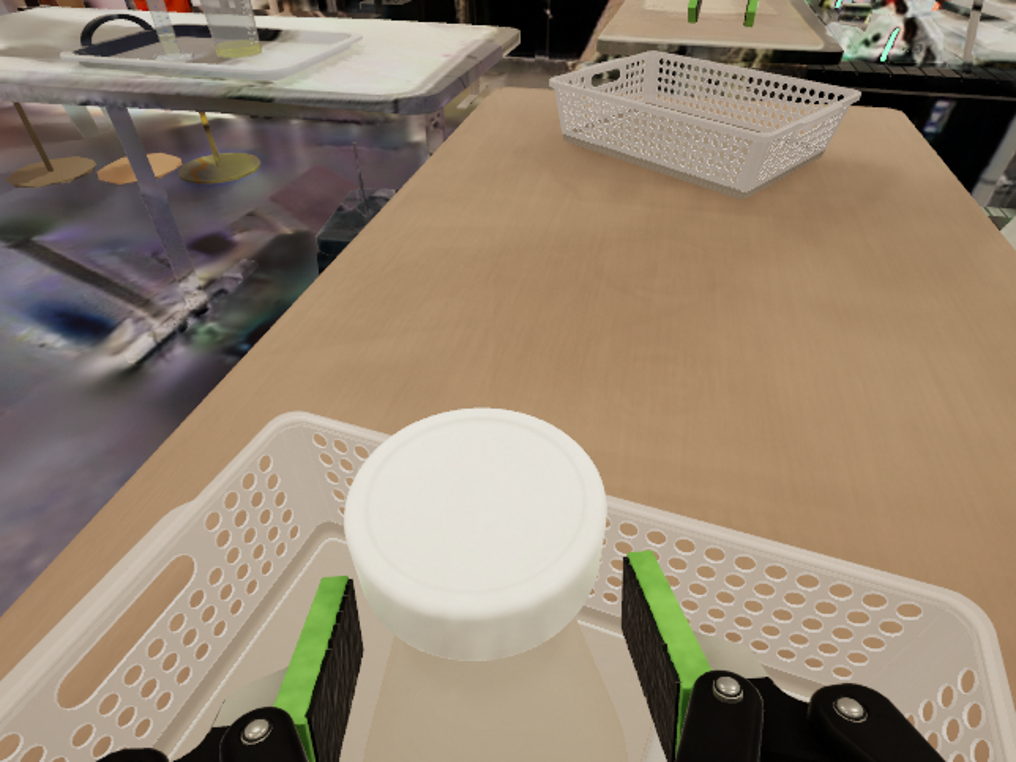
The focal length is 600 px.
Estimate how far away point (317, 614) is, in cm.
13.0
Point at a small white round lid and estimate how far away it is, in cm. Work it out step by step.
Position in the image: (463, 491)
Endpoints: (345, 534), (604, 534)
Apparent size = 604 - 345 = 259 px
Physical size ≈ 5.0 cm
Depth = focal length × physical size / apparent size = 600 × 5.0 / 259 = 11.6 cm
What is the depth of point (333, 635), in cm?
12.5
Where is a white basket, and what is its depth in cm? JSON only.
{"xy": [756, 166], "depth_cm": 60.8}
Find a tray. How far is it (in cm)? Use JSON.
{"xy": [317, 46], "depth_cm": 121.9}
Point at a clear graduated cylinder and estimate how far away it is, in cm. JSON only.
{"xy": [169, 38], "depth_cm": 111.1}
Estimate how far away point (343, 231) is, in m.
1.147
